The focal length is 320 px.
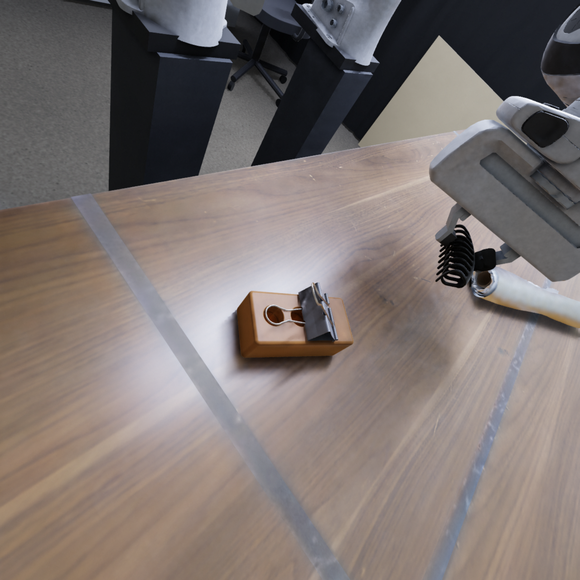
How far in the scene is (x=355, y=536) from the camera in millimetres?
274

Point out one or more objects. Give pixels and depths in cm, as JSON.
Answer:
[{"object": "binder clip", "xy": [312, 311], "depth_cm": 30.2}, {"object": "brown block", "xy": [255, 325], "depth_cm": 28.2}, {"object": "silver aluminum foil roll", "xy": [539, 299], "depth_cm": 56.7}]

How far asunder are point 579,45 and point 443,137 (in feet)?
2.21

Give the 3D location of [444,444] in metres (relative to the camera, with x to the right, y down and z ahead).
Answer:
(0.178, 0.179, 0.367)

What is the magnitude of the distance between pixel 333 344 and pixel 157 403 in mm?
165

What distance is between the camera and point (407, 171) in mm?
679

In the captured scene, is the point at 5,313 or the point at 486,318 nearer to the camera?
the point at 5,313

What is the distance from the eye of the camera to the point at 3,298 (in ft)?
0.79

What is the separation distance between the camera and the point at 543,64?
333mm

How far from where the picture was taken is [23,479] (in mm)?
200

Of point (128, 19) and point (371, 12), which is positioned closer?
point (128, 19)

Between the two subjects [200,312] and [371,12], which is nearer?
[200,312]

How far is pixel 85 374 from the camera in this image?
241 mm

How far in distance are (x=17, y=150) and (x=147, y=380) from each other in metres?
1.50

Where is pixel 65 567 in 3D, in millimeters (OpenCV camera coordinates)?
(-134, 166, 190)

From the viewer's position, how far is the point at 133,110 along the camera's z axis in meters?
0.59

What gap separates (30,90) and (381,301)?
182.3cm

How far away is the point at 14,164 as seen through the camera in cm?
120.5
